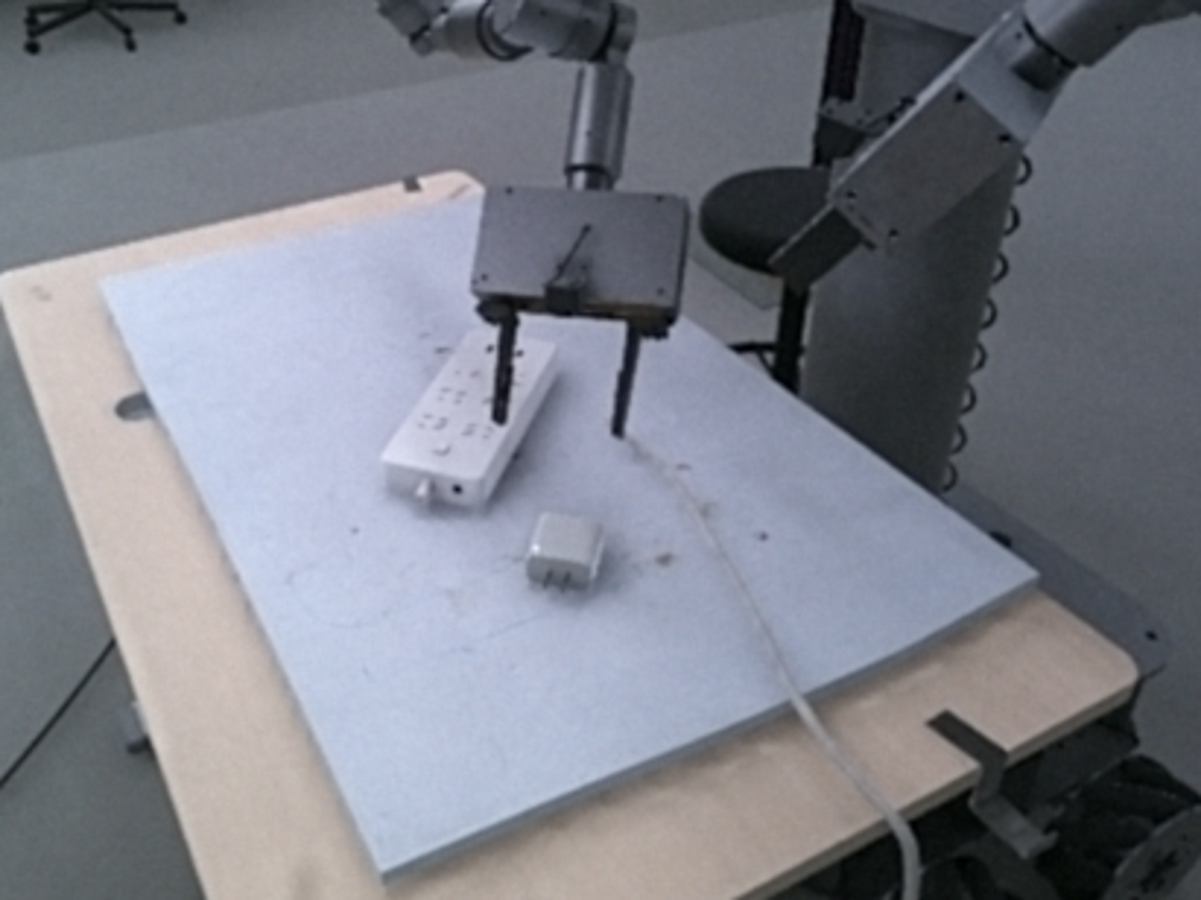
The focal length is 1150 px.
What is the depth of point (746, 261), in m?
1.656
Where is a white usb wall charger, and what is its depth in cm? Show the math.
Location: (577, 556)
Endpoints: (528, 547), (598, 559)
Size in the image = sqrt((598 - 528)^2 + (559 - 547)^2) = 71 px
Physical size ≈ 5.0 cm
Distance = focal length * physical size / size in the image = 1150 * 5.0 / 71 = 81.0 cm
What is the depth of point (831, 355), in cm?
111.5
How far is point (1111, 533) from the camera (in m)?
1.816
